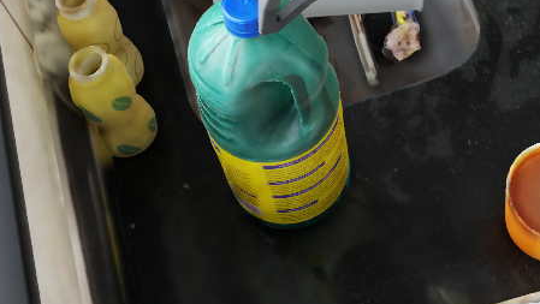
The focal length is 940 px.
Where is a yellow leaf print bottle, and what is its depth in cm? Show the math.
Pixel: (95, 84)
Opposite edges: (87, 116), (134, 84)
Apparent size = √((134 − 87)² + (116 − 84)²) = 57 px
Actual size ≈ 4.9 cm
Distance from the camera = focal length × actual size / apparent size = 940 × 4.9 / 57 = 80.8 cm
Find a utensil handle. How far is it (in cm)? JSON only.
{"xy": [360, 31], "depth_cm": 113.1}
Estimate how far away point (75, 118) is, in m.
0.816
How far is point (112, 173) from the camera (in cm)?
87.3
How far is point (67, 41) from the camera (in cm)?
85.8
